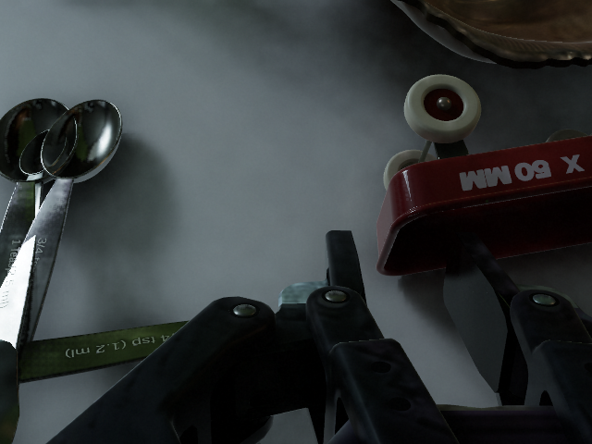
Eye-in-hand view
(1) Figure out whether the toy cart at x=562, y=211 or pixel x=283, y=15 is nearer the camera.
Solution: the toy cart at x=562, y=211
(2) Does the camera see pixel x=404, y=416 from a shorter distance than pixel x=498, y=164?
Solution: yes
(3) Which is nearest the camera out of pixel x=356, y=384 and pixel x=69, y=78?
Solution: pixel x=356, y=384
(4) Determine whether pixel x=503, y=178 or pixel x=130, y=180 is closer to the camera.
Solution: pixel x=503, y=178
(5) Taking depth into account, what's the distance between pixel x=503, y=178 and the toy cart at x=562, y=211?
Solution: 58 millimeters
(6) If you measured straight from pixel x=283, y=15 to pixel x=404, y=416 with a ruler, what would you get?
Solution: 234 millimeters
